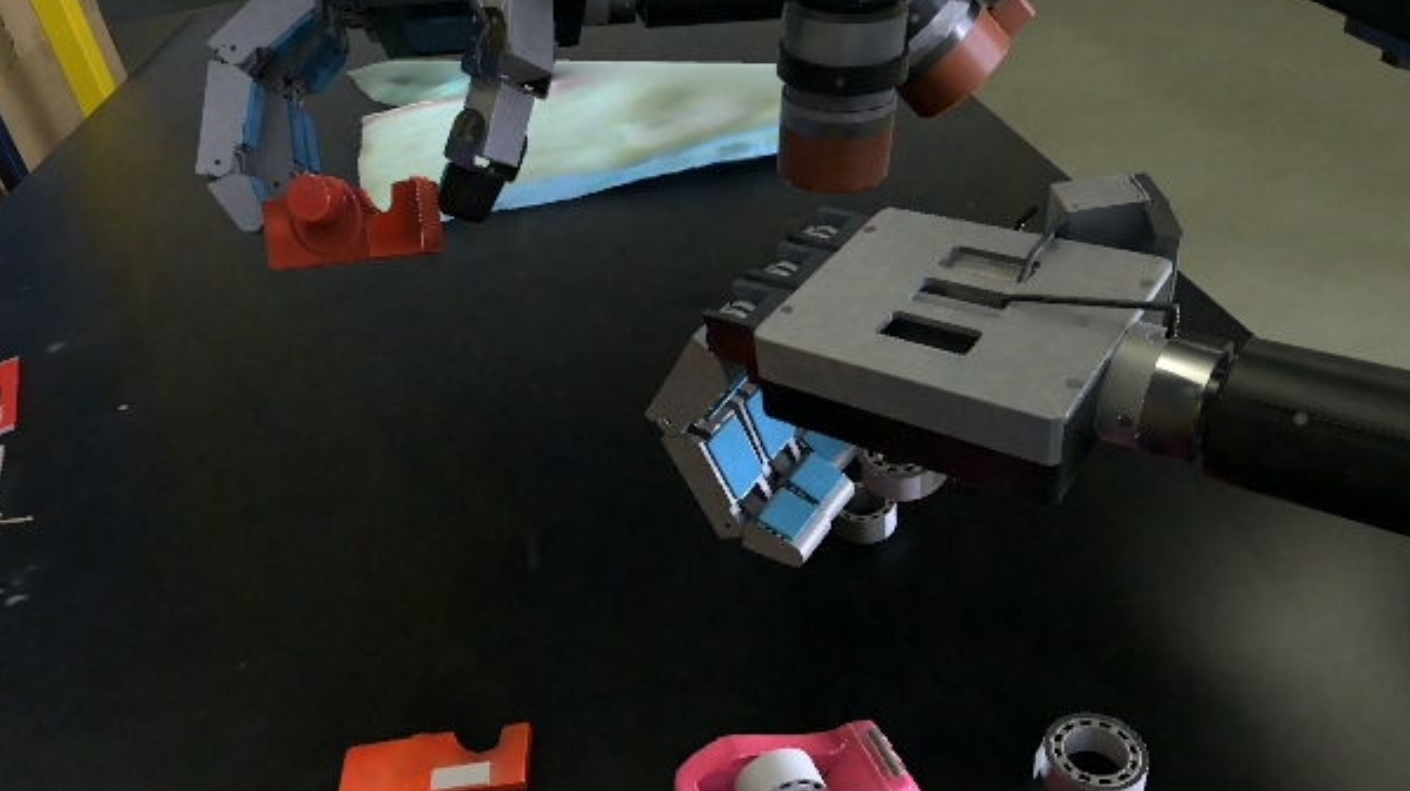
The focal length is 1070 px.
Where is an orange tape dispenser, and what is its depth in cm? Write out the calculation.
Position in the image: (342, 217)
Endpoints: (347, 183), (355, 260)
Apparent span = sqrt((355 - 347)^2 + (260 - 183)^2) = 77 px
Real span ≈ 3.8 cm
Distance = focal length * real span / apparent span = 1070 * 3.8 / 77 = 52.8 cm
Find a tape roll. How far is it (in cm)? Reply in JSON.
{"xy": [1076, 738], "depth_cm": 46.4}
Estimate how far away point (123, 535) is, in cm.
72.5
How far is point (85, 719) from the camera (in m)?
0.588
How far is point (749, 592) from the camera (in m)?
0.584
